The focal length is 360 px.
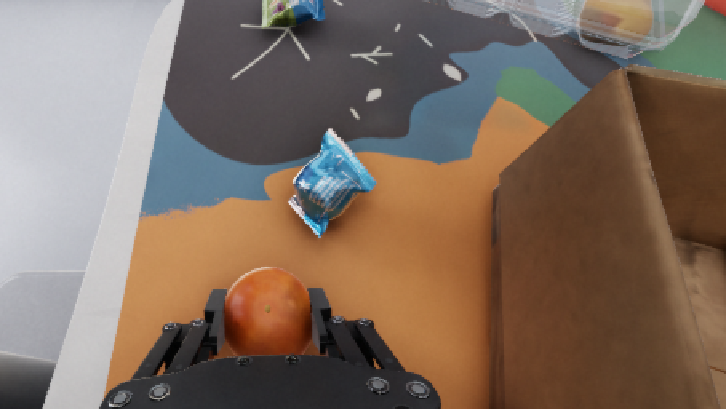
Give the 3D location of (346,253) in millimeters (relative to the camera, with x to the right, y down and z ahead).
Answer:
(-14, 26, 212)

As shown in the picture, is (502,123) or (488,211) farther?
(502,123)

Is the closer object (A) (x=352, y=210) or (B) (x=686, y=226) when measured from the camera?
(A) (x=352, y=210)

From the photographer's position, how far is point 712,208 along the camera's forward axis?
237 millimetres

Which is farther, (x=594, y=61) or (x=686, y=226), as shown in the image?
(x=594, y=61)

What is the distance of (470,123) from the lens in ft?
0.917

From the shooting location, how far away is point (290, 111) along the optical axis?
9.80 inches

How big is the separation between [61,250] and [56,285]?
33.2cm

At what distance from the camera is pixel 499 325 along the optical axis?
0.207 meters

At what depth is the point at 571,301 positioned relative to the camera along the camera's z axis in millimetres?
157

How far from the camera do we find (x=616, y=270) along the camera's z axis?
14.3 cm

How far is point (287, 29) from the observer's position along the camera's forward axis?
0.946ft

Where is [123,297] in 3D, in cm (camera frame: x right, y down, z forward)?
(-12.6, 5.0, 16.8)

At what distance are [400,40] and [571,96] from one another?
130 millimetres

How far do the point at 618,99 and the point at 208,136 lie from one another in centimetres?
20.4

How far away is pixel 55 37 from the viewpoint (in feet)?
3.452

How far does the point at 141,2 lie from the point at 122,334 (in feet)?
5.324
